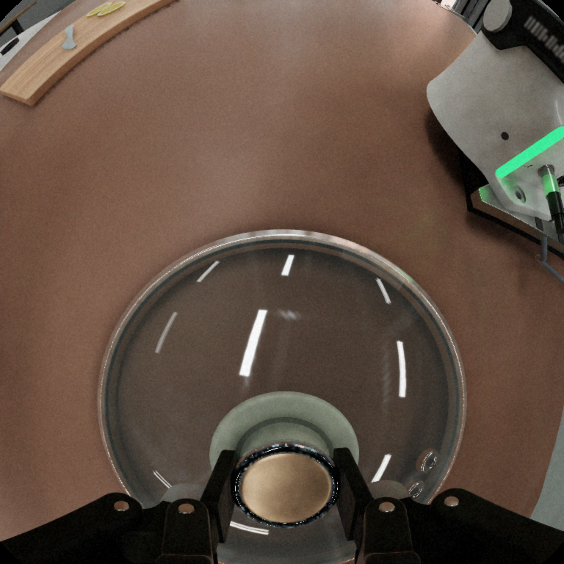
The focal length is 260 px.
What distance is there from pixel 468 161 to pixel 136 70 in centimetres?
36.2

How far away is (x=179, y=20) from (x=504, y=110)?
16.66 inches

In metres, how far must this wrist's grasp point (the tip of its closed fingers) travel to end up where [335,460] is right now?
0.02

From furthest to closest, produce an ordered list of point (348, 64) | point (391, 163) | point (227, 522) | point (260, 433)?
point (348, 64) → point (391, 163) → point (260, 433) → point (227, 522)

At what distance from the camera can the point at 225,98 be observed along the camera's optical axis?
0.631 ft

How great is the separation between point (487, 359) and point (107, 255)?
0.30 m

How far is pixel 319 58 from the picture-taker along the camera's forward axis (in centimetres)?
21.3

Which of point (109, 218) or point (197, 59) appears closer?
point (109, 218)

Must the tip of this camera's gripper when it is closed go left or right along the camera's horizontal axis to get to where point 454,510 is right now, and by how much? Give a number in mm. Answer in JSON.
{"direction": "right", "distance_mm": 44}

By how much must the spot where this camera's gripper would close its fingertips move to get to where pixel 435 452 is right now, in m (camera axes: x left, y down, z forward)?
(-0.088, 0.019, 0.017)

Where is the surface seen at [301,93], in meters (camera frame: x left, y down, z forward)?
(-0.018, -0.171, 0.198)

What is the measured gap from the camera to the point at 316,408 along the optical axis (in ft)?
0.34

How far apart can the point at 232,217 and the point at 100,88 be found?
0.833 ft

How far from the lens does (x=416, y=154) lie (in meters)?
0.19

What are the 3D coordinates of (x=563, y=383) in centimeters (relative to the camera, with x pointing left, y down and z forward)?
(-31.6, 11.4, 15.7)

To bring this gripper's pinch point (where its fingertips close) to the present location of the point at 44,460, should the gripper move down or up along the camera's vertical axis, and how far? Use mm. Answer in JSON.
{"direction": "down", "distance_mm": 74}

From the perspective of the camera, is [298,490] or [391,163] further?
[391,163]

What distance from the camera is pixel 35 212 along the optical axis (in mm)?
164

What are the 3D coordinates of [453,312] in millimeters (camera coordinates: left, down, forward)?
(-126, 22, 166)

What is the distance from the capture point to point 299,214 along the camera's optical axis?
0.17 metres

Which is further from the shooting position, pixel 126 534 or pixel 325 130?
pixel 325 130

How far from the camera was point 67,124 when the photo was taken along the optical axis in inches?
7.26

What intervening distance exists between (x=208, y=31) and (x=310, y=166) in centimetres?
26.6

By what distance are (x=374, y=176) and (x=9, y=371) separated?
35.6 centimetres

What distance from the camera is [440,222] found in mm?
179

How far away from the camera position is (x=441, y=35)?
0.27 meters

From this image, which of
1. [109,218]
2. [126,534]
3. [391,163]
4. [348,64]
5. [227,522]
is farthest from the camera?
[348,64]
